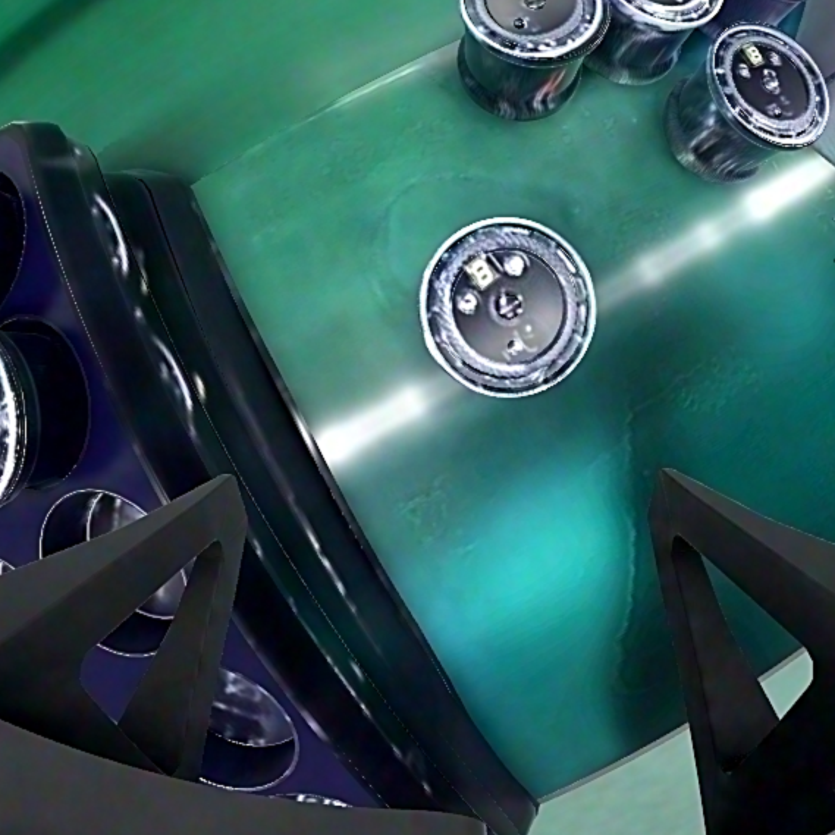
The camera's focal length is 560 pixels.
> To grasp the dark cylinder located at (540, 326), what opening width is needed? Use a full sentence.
The breadth of the dark cylinder located at (540, 326) is about 7.1 cm.
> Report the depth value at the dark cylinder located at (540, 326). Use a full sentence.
The dark cylinder located at (540, 326) appears at a camera distance of 22.0 cm.
